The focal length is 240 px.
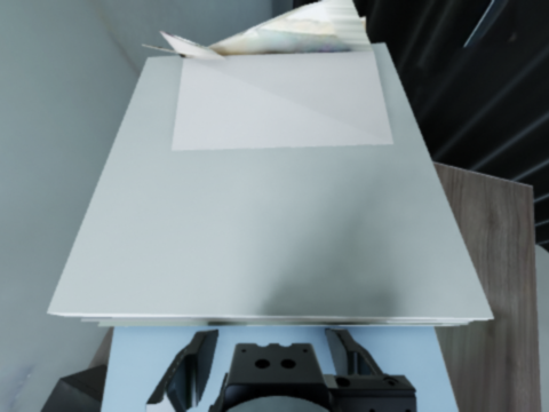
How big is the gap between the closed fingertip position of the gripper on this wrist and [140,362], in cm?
10.8

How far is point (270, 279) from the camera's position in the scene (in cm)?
13.9

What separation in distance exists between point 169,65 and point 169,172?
0.445 feet

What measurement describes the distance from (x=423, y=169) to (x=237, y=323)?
170 millimetres

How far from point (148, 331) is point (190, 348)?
0.09m

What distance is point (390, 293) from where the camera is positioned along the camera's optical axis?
0.438 ft

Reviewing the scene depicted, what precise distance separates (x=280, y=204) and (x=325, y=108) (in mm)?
91

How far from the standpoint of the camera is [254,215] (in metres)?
0.16

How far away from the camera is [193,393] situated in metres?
0.13

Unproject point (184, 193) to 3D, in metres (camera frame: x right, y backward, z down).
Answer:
(-0.064, -0.168, -0.008)

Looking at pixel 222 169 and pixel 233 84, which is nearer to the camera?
pixel 222 169

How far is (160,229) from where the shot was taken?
156mm

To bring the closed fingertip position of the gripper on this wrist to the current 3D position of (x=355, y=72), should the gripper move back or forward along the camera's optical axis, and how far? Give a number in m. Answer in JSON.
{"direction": "forward", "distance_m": 0.024}

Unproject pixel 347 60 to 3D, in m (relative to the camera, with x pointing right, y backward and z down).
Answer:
(0.064, -0.214, -0.128)

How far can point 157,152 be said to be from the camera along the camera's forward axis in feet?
0.61

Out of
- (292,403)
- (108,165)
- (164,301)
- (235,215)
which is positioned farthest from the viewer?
(108,165)

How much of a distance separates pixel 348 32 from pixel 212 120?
137mm

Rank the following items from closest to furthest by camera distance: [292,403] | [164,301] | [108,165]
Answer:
[292,403] < [164,301] < [108,165]

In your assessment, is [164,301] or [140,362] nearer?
[164,301]

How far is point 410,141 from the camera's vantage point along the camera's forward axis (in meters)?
0.18

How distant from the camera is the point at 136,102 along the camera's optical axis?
8.53 inches

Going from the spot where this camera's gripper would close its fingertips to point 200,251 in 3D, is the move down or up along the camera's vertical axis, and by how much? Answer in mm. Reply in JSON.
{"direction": "up", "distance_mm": 66}

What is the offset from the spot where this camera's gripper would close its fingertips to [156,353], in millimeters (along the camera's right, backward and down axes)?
(-92, -6, 23)

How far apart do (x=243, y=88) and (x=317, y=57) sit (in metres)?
0.07

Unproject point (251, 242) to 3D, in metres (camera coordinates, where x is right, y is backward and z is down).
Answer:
(-0.015, -0.150, 0.023)

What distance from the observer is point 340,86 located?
20.2 centimetres

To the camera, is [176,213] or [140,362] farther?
[140,362]
